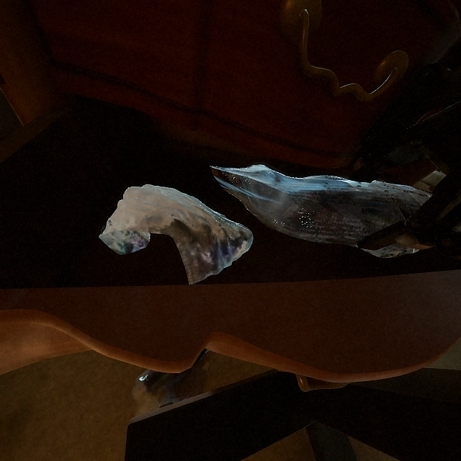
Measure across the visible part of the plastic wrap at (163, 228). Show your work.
Actual span ≈ 11.3 cm
Endpoints: (116, 208), (236, 259)
Span in the image = √((236 − 116)² + (259 − 208)²) = 130 px
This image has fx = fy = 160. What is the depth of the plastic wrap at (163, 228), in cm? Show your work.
Distance from the camera = focal length × actual span / span in the image = 160 × 11.3 / 130 = 13.9 cm
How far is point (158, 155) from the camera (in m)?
0.261
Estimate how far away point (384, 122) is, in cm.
13.8
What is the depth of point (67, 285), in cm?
12.6
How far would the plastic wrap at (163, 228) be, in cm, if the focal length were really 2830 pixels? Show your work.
Distance from the camera = focal length × actual span / span in the image = 2830 × 11.3 / 130 = 246.0 cm
